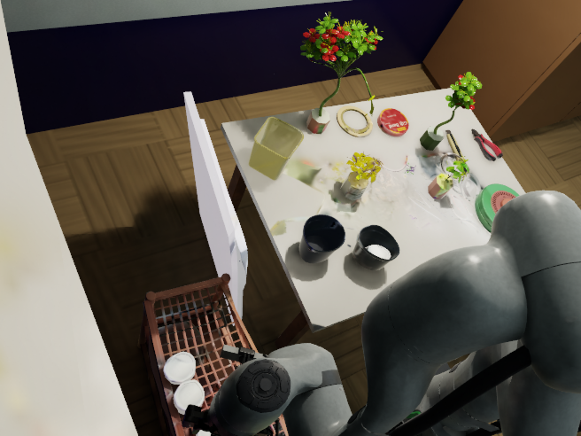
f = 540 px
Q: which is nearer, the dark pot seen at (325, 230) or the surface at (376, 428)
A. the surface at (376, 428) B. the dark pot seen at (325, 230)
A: A
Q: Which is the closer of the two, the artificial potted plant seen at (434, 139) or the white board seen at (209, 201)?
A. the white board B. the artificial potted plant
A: A
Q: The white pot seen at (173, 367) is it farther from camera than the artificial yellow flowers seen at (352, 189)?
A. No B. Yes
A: A
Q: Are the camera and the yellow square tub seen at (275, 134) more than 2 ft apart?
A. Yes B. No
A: A
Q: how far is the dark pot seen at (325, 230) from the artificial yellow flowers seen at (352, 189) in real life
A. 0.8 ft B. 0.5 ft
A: B
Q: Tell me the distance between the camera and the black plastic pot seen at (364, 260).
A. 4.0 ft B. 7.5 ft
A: A
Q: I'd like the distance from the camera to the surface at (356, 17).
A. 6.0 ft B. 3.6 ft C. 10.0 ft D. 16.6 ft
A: A
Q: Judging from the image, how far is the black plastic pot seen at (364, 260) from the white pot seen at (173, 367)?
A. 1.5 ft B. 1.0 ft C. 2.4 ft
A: A
